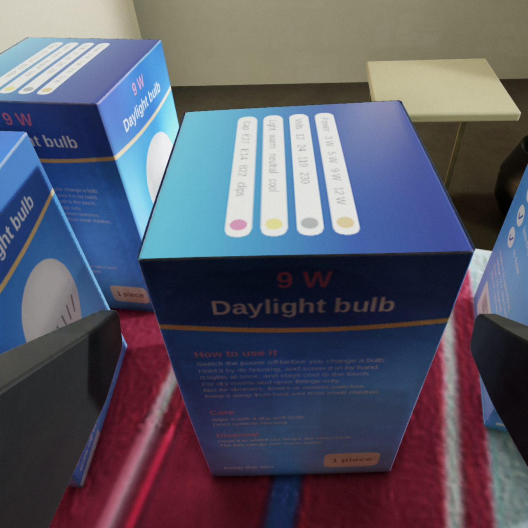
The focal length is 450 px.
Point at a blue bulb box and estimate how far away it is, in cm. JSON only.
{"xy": [291, 208], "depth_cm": 10.1}
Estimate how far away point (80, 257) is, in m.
0.17
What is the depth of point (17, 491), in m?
0.07
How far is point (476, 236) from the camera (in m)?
1.39
